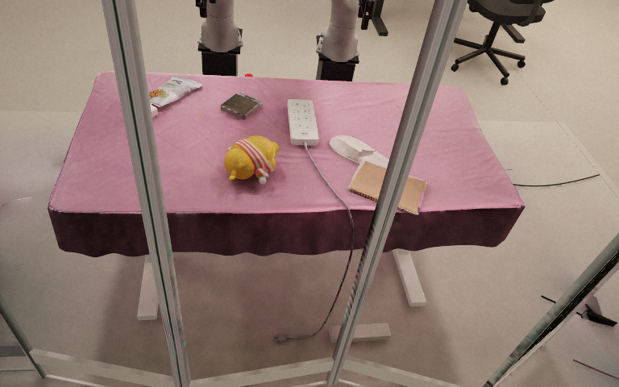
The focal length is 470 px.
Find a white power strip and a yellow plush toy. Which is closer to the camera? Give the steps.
White power strip: pixel (298, 132), depth: about 157.7 cm
Yellow plush toy: pixel (258, 149), depth: about 139.1 cm
Comparison: 139.1 < 157.7
Closer: yellow plush toy
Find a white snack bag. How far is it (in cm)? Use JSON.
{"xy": [168, 95], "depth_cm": 163.8}
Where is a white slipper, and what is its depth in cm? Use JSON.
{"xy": [353, 146], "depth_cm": 155.2}
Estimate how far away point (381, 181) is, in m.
1.482
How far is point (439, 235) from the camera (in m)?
1.517
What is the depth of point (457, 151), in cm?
165.6
